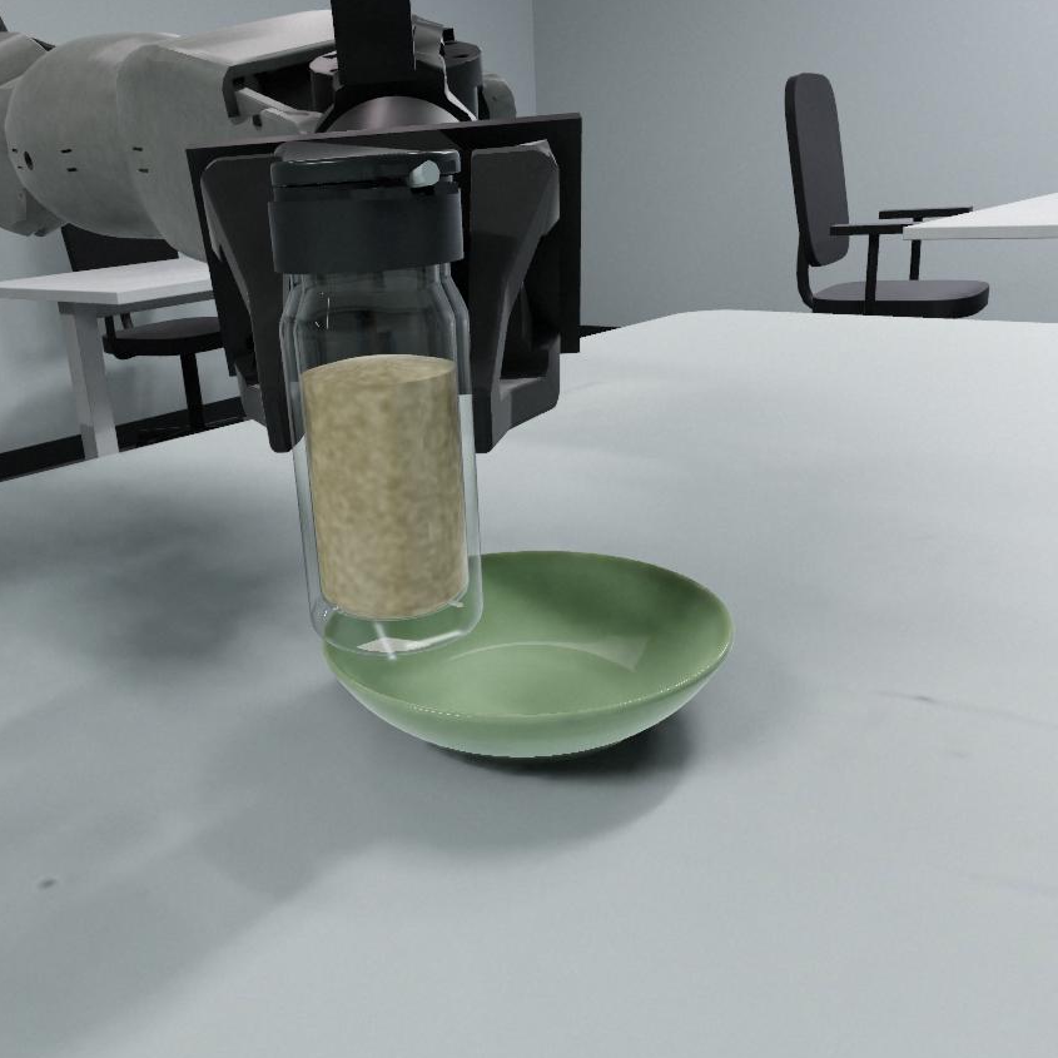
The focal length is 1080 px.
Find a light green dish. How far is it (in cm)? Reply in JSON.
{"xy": [587, 640], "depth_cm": 29.2}
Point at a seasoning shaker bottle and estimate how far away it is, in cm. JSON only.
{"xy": [361, 511], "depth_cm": 21.2}
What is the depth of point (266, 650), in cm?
31.7
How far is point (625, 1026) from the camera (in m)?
0.17
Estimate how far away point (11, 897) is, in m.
0.21
